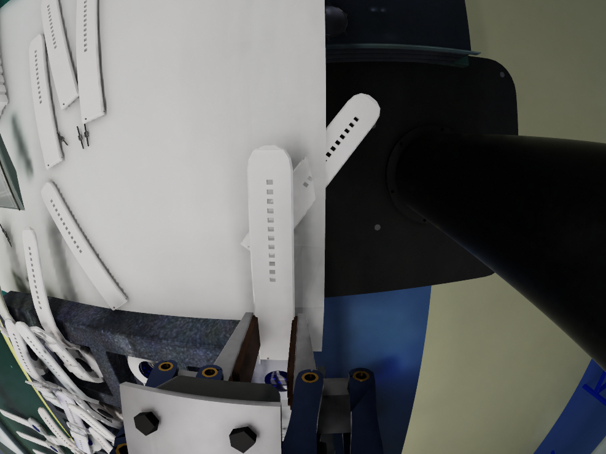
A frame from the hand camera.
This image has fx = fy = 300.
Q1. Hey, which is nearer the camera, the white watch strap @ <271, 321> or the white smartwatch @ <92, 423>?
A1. white watch strap

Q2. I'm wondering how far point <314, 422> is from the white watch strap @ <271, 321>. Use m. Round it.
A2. 0.08

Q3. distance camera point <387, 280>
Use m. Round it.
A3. 0.60

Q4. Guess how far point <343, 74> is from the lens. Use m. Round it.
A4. 0.48

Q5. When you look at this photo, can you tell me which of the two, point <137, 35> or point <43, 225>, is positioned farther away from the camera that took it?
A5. point <43, 225>

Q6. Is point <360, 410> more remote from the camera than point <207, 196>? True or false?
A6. false

